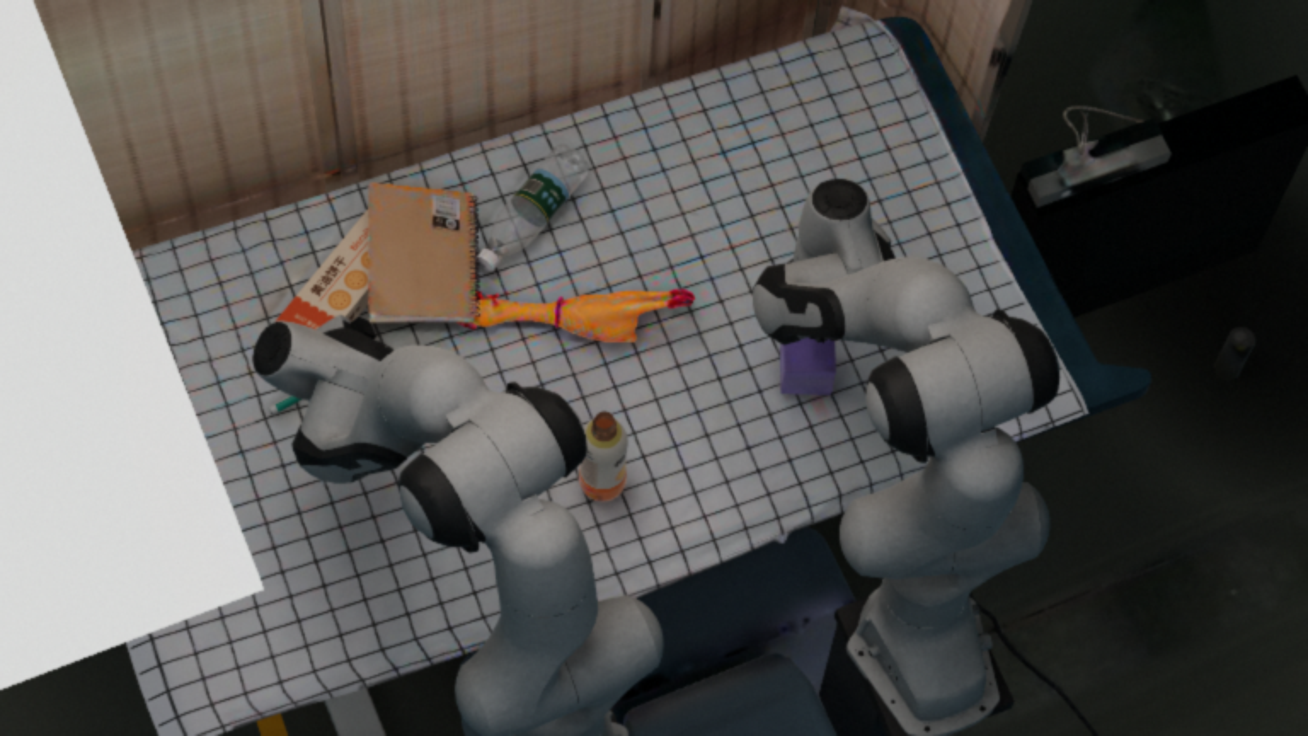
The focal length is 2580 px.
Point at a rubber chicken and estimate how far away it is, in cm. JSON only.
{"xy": [617, 319], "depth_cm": 360.3}
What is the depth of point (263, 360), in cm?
316.9
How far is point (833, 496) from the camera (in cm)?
355.5
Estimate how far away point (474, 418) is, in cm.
284.0
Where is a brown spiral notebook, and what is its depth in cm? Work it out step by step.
Pixel: (436, 230)
Opposite edges: (367, 252), (478, 252)
Size in pixels = 478 - 367 = 111 px
Physical size ≈ 15.6 cm
Depth = focal length * physical size / size in pixels = 2580 * 15.6 / 111 = 362.6 cm
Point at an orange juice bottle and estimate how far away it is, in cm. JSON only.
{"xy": [598, 459], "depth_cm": 340.5}
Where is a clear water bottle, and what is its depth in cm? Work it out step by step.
Pixel: (556, 193)
Opposite edges: (493, 253), (578, 151)
Size in pixels = sqrt((578 - 493)^2 + (253 - 151)^2) = 133 px
Physical size ≈ 19.9 cm
Depth = focal length * physical size / size in pixels = 2580 * 19.9 / 133 = 386.0 cm
